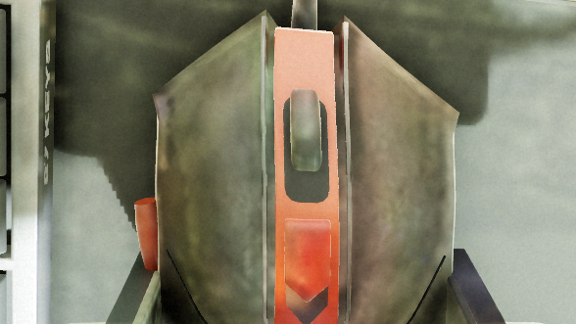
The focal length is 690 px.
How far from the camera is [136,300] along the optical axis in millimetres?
134

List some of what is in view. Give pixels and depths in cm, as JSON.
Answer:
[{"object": "black computer mouse", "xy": [276, 155], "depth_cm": 13.2}]

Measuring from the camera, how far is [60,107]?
0.559ft

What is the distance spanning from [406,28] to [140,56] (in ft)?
0.21

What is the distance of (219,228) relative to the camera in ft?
0.44

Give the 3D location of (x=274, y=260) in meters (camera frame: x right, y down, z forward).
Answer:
(-0.003, 0.019, 0.132)

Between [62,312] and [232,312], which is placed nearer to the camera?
[232,312]

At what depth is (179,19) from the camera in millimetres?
164

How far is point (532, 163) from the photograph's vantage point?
0.567 feet

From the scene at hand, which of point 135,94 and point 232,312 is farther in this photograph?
point 135,94

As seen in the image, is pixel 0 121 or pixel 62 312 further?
pixel 62 312

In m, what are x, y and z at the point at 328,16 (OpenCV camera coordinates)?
(0.010, -0.034, 0.163)

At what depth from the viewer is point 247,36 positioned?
13.8 centimetres

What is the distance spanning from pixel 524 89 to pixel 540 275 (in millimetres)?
51

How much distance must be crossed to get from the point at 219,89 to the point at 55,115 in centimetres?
5.5

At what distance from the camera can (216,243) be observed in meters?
0.14

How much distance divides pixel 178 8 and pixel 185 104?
3.3cm

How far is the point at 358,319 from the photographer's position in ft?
0.44
